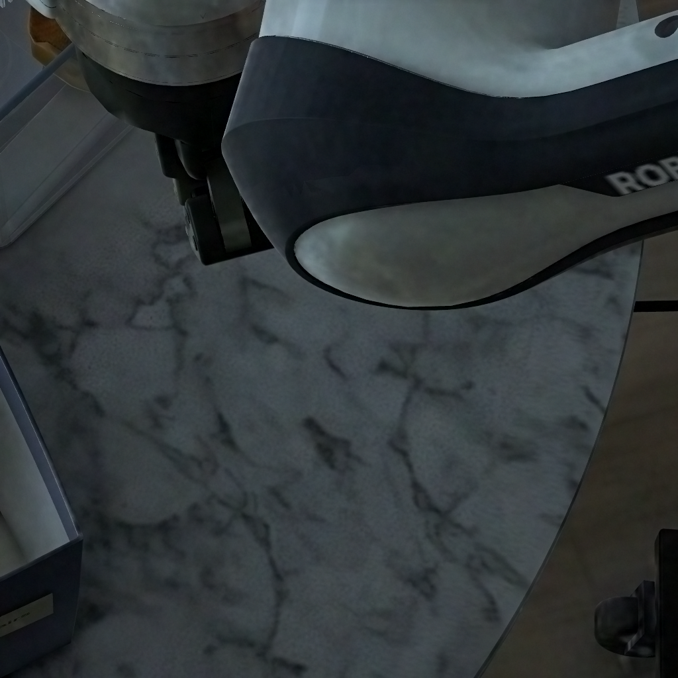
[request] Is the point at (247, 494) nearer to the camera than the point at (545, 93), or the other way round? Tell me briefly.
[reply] Going with the point at (545, 93).
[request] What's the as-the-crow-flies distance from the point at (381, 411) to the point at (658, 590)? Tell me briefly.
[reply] About 2.2 ft, straight-line.
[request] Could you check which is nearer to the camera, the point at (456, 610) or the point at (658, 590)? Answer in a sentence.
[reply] Pretty sure it's the point at (456, 610).
